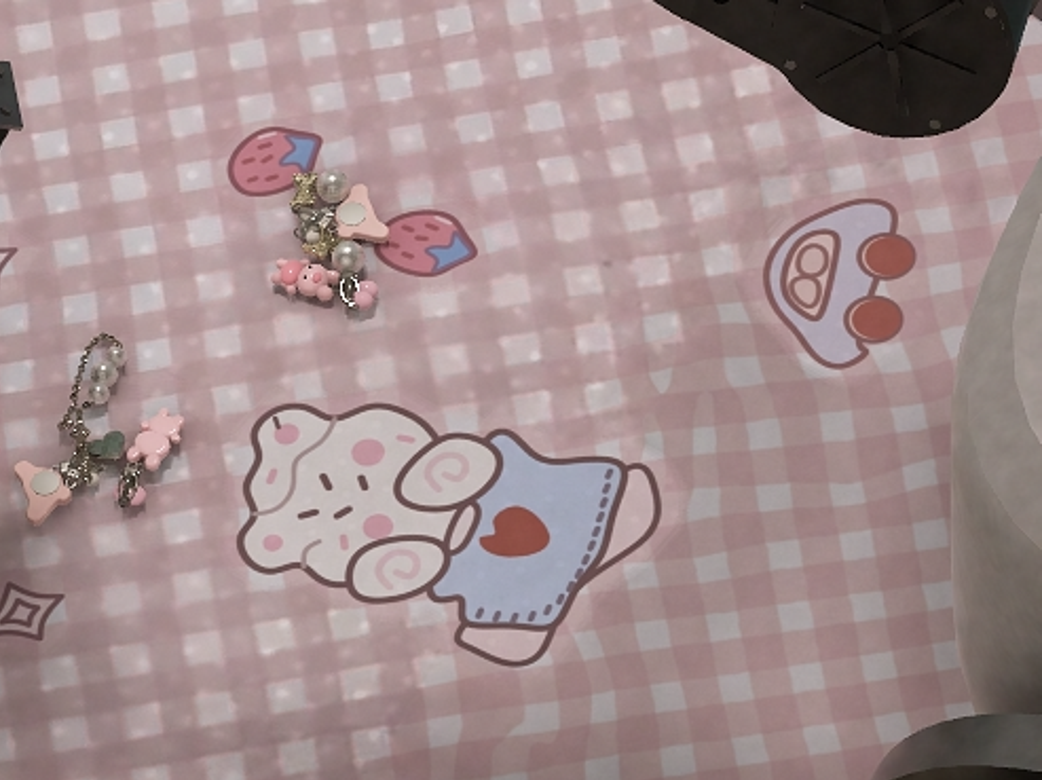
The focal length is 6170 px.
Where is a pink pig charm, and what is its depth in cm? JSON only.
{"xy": [354, 294], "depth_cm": 211.9}
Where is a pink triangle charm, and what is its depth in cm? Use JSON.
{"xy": [43, 483], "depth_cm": 208.9}
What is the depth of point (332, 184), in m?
2.142
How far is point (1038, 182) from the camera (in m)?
1.384
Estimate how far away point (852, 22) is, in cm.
181.0
